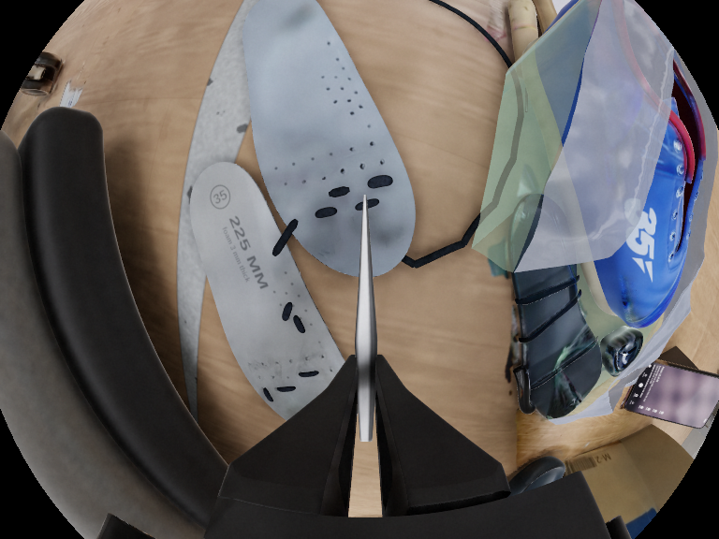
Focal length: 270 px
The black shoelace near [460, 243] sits 16 centimetres from the camera.
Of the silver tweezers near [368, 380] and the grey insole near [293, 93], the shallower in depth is the silver tweezers.
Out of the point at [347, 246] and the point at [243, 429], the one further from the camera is the point at [243, 429].
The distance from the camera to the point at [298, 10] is 12 centimetres.
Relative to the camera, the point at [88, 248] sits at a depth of 10 centimetres.
